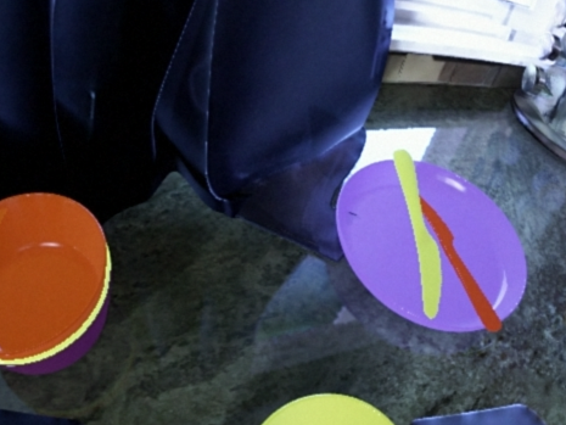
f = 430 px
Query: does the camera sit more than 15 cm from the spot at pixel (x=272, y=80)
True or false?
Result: true
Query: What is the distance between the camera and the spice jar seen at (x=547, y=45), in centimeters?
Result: Around 49.1 cm.
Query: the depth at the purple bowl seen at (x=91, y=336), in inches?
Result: It's 9.2 in away.
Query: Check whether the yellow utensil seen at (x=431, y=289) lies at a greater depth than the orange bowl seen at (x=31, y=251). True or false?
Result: true
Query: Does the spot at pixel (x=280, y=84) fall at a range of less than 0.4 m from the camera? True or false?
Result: true
